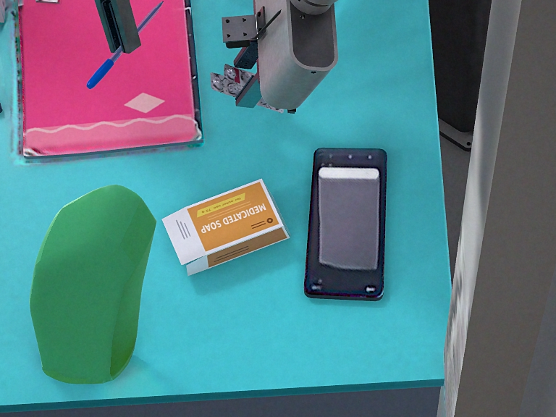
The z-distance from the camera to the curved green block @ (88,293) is 1.77 metres.
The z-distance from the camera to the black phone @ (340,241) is 1.93 metres.
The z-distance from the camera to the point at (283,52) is 1.78 metres.
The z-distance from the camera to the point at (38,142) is 1.99 metres.
